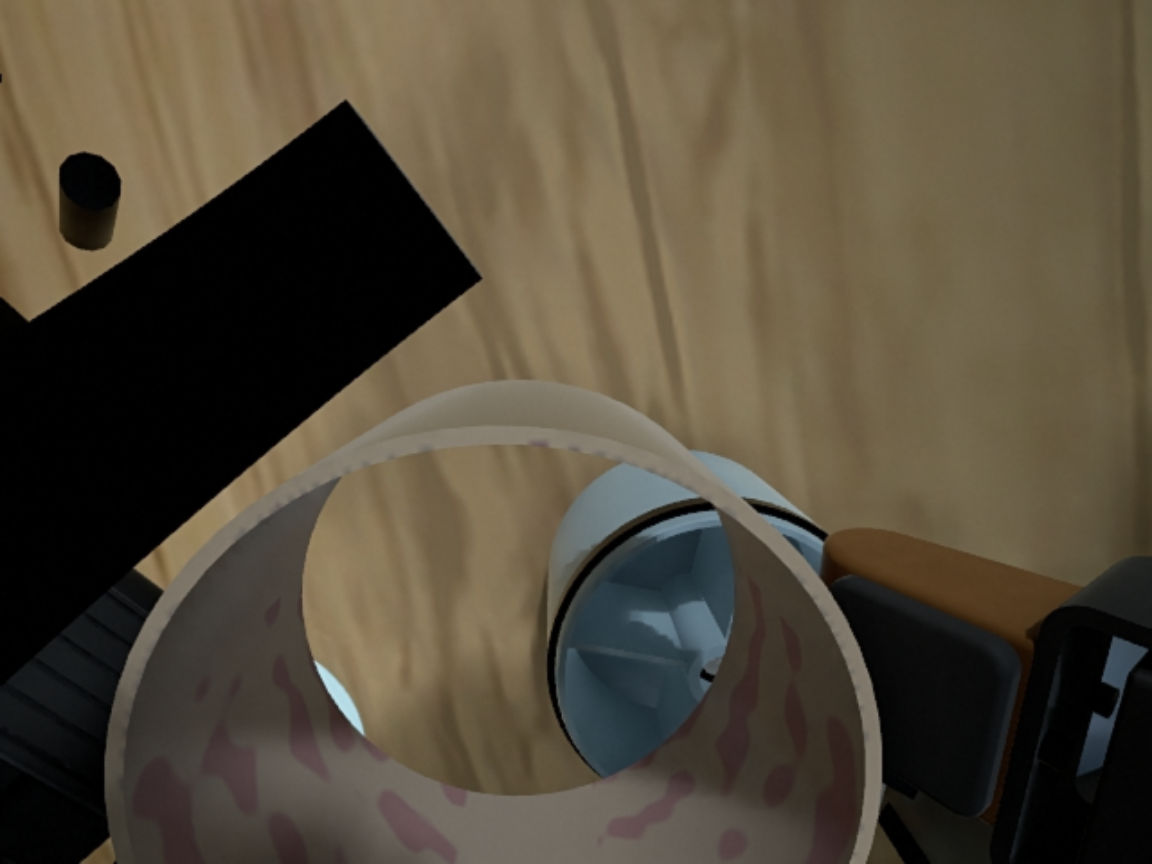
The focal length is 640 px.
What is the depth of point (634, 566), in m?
0.169
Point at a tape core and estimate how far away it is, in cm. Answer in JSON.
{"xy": [182, 774], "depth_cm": 7.5}
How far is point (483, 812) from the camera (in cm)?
11.5
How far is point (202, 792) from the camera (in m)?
0.078
